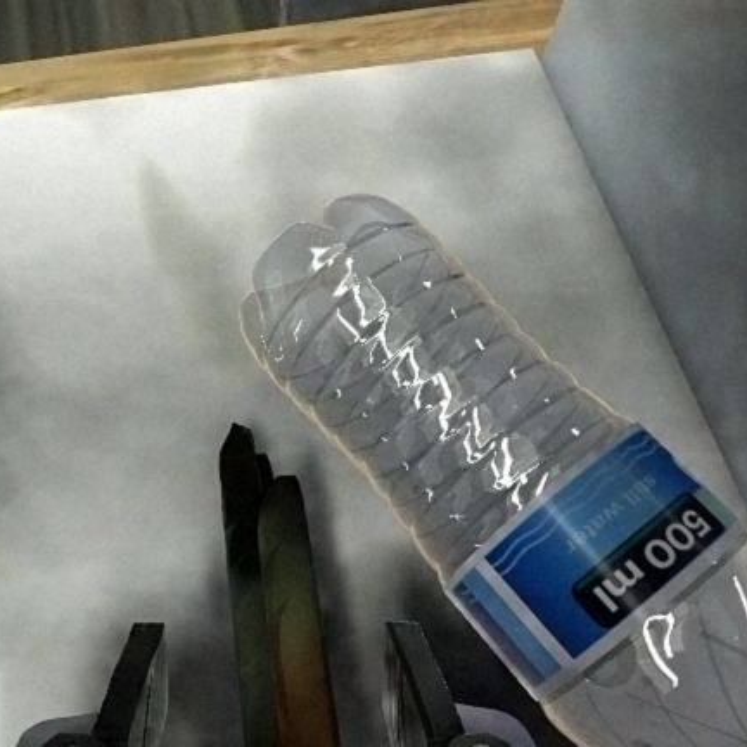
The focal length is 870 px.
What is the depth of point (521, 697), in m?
0.23
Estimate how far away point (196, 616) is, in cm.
24.4
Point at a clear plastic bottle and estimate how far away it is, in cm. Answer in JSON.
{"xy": [417, 374], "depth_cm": 21.5}
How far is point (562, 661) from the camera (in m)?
0.19
